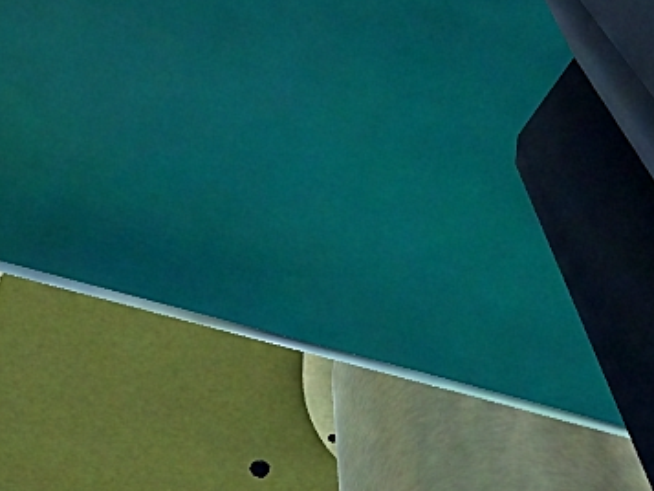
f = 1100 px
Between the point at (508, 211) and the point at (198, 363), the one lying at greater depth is the point at (198, 363).
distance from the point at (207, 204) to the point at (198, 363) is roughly 485 mm
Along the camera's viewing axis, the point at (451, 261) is 189 mm out.
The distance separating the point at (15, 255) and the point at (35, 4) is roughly 44 mm.
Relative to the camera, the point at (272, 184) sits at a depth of 182 mm.
